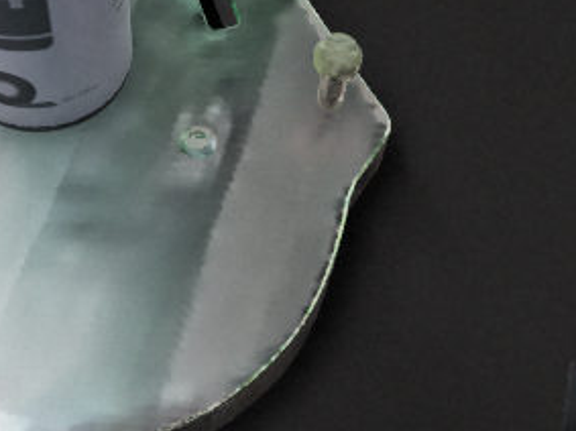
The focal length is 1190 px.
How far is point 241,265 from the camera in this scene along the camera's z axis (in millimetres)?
316

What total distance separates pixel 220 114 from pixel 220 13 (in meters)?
0.05

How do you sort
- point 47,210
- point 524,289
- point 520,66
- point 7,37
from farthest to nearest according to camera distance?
point 520,66
point 524,289
point 47,210
point 7,37

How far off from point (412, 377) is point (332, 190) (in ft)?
0.18

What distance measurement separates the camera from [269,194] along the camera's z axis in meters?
0.33

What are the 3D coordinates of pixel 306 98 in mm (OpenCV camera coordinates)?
(5, -34, 344)

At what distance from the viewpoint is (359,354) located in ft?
1.08

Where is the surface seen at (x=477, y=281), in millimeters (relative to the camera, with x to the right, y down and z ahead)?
(54, 19, 343)

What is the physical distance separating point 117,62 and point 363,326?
0.328 feet

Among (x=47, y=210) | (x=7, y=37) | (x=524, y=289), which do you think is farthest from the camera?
(x=524, y=289)

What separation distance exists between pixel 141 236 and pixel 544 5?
163 mm

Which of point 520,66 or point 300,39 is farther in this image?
point 520,66

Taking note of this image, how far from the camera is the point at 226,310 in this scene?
0.31 meters

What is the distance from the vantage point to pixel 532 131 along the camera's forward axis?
370 millimetres

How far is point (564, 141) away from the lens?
36.9 cm

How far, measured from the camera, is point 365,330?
333 millimetres

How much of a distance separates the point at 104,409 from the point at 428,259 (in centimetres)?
10.6

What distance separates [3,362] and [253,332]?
0.210ft

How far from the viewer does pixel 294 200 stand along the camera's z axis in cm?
32.7

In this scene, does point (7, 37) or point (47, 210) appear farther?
point (47, 210)

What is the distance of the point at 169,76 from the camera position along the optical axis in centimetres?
34.5

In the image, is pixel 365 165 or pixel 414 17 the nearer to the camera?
pixel 365 165

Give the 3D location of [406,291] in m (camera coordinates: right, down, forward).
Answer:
(0.033, 0.021, 0.339)
